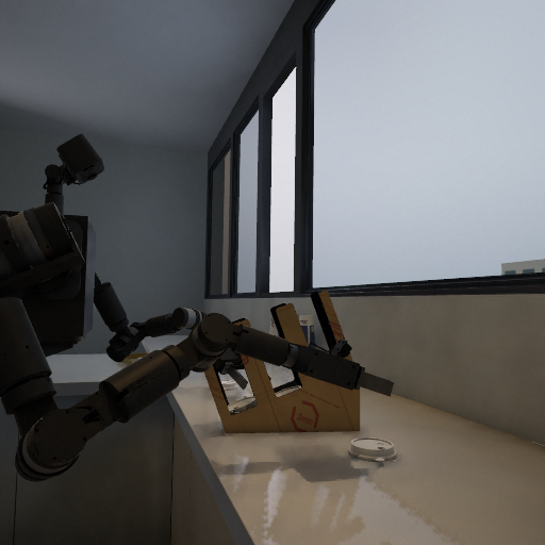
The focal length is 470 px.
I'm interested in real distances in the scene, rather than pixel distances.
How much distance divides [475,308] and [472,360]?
12.6cm

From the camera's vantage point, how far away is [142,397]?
2.123 ft

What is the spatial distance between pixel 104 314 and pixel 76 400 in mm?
350

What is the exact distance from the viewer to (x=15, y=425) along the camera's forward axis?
1544 mm

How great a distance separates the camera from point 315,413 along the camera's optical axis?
3.312 feet

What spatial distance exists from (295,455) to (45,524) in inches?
45.99

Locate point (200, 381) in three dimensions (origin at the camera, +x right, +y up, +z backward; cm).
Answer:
(-25.0, -37.9, -163.5)

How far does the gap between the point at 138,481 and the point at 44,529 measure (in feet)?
1.056

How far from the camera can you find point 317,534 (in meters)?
0.559

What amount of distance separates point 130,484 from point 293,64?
2230 mm

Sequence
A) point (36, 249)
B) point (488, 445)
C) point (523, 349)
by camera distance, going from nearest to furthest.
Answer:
point (36, 249)
point (488, 445)
point (523, 349)

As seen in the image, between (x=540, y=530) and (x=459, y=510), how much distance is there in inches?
3.73

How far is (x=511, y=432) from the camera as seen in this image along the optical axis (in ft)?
3.326

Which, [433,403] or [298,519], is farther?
[433,403]

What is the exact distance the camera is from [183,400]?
4.303 feet

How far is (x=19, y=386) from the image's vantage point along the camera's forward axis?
24.41 inches

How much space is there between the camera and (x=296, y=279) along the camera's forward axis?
234.8 cm

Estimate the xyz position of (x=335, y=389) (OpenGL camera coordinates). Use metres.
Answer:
(0.137, -0.252, -1.018)

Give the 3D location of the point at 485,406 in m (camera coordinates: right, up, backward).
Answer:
(0.493, -0.309, -1.087)

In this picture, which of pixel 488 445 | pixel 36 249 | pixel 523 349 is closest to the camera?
pixel 36 249

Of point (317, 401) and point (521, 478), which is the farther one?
point (317, 401)

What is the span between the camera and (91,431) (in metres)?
0.607
